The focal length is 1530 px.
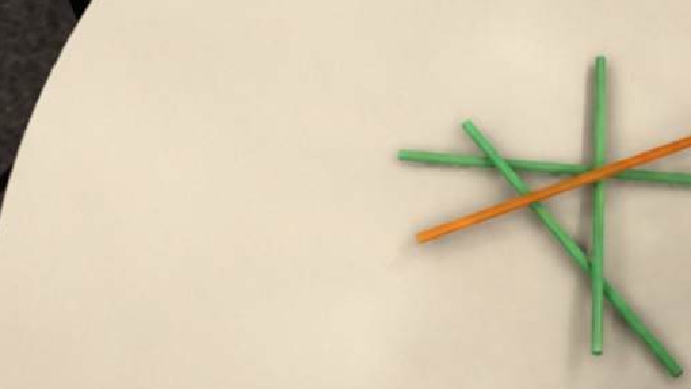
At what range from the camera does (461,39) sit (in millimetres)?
1201

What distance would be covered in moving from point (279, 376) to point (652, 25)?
0.406 meters

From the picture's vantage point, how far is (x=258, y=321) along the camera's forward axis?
1.094 metres

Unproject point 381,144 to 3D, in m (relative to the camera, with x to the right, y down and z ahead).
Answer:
(0.027, -0.038, 1.159)

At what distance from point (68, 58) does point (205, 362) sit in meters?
0.298

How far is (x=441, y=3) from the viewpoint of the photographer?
48.11 inches

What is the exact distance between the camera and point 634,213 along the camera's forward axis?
110.6 centimetres

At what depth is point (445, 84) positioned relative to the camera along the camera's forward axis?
3.875 feet

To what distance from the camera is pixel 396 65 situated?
3.921 feet

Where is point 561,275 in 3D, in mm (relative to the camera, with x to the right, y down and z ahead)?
(155, 58, 1087)

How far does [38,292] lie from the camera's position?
112.5 cm

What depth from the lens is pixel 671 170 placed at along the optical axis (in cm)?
112.1

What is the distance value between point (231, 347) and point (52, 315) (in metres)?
0.135

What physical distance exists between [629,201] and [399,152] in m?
0.175

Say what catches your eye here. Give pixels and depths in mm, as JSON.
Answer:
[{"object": "green stick", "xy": [596, 293], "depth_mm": 1055}, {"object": "orange stick", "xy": [451, 227], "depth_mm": 1095}]
